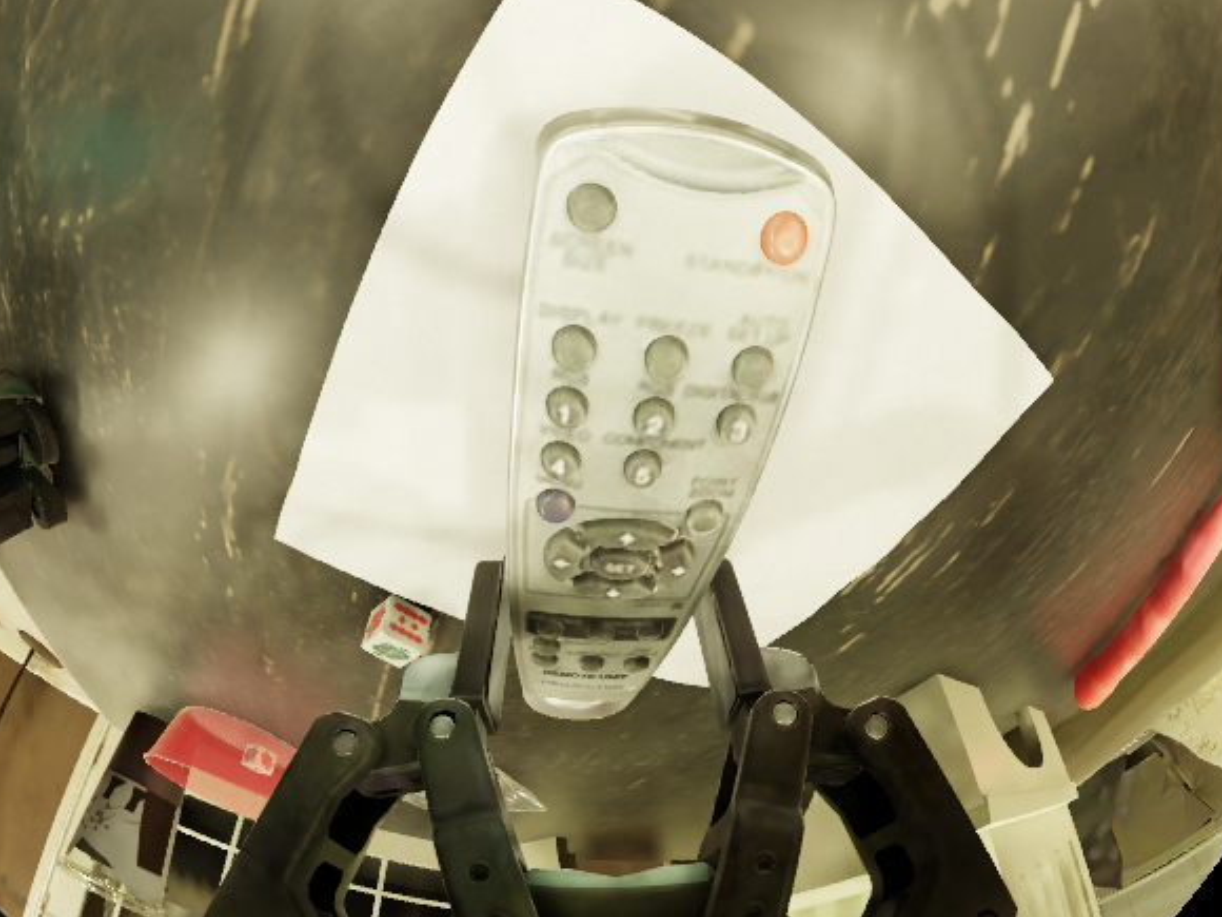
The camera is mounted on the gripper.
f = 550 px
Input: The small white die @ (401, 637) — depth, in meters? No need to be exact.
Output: 0.15 meters
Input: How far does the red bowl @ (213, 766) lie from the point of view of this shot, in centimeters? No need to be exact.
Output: 21 centimeters
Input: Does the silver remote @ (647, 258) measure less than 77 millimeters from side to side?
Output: Yes
